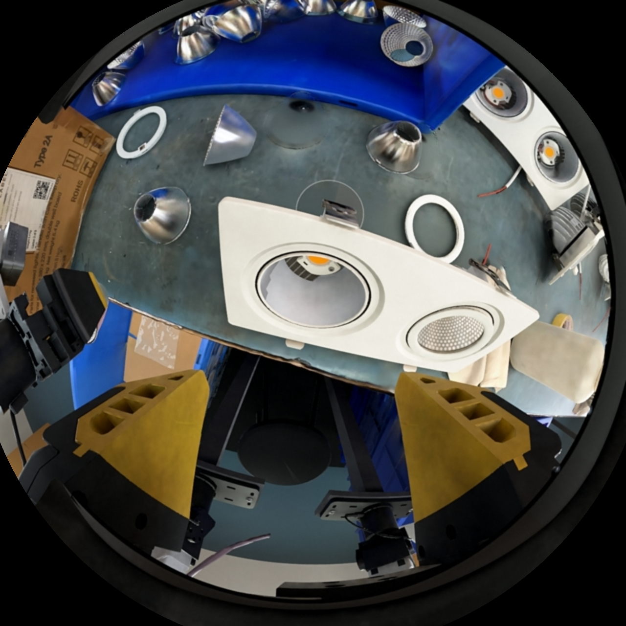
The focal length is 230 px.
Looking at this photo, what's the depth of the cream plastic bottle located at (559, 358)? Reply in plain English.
In this image, the depth of the cream plastic bottle located at (559, 358) is roughly 7.5 inches.
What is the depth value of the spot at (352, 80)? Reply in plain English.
The camera sees the spot at (352, 80) at a depth of 7.4 inches.
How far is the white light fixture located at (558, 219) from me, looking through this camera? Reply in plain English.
The range from the camera to the white light fixture located at (558, 219) is 8.6 inches.
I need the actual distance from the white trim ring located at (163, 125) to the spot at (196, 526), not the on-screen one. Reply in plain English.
Measured in 3D, the distance from the white trim ring located at (163, 125) to the spot at (196, 526) is 20.4 inches.
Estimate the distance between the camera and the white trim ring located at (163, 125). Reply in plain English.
The estimated depth of the white trim ring located at (163, 125) from the camera is 7.6 inches.
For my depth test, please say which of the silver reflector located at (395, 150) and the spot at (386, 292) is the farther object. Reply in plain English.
Checking the silver reflector located at (395, 150) against the spot at (386, 292), the farther from the camera turns out to be the silver reflector located at (395, 150).
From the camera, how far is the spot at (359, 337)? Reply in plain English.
The camera sees the spot at (359, 337) at a depth of 8.7 inches.
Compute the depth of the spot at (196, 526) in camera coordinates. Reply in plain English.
The range from the camera to the spot at (196, 526) is 6.9 inches.
